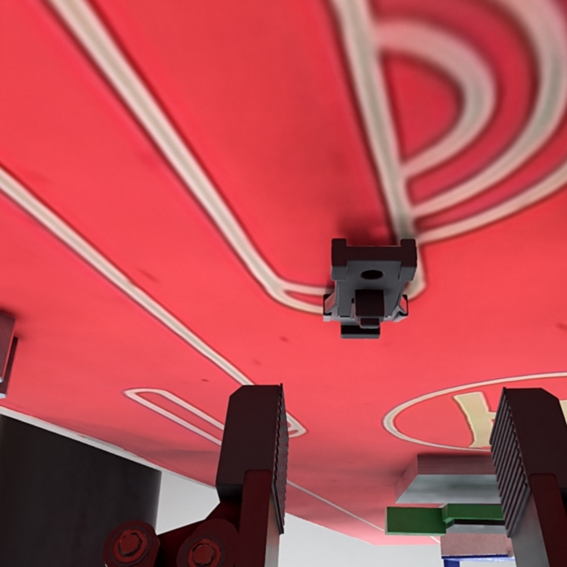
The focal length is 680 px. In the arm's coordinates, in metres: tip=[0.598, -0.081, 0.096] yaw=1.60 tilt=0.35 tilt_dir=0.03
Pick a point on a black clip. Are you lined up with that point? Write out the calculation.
Black clip: at (368, 283)
Spot straight below the gripper: (385, 272)
Gap right in the image ≈ -0.002 m
Gap up in the image ≈ -0.005 m
Image right, in the arm's axes = (cos(yaw), sin(yaw)) = (cos(1.60), sin(1.60)) = (-0.029, 1.000)
Image up, in the arm's axes = (-sin(yaw), cos(yaw)) = (-1.000, -0.029)
Move = gap right × image right + gap up × image up = -0.002 × (-0.029, 1.000) + (-0.005) × (-1.000, -0.029) = (0.005, -0.002) m
Target = tip + move = (0.598, -0.081) + (0.005, -0.002) = (0.603, -0.083) m
Distance to move = √(0.005² + (-0.002)²) = 0.005 m
Lined up (within 0.02 m)? 0.005 < 0.02, so yes
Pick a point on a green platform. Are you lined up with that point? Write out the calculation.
Green platform: at (432, 521)
Spot straight below the gripper: (385, 272)
Gap right in the image ≈ 0.047 m
Gap up in the image ≈ -0.304 m
Image right, in the arm's axes = (cos(yaw), sin(yaw)) = (cos(1.60), sin(1.60)) = (-0.029, 1.000)
Image up, in the arm's axes = (-sin(yaw), cos(yaw)) = (-1.000, -0.029)
Move = gap right × image right + gap up × image up = 0.047 × (-0.029, 1.000) + (-0.304) × (-1.000, -0.029) = (0.303, 0.056) m
Target = tip + move = (0.598, -0.081) + (0.303, 0.056) = (0.901, -0.025) m
Distance to move = √(0.303² + 0.056²) = 0.308 m
Lined up (within 0.02 m)? 0.308 ≥ 0.02, so no
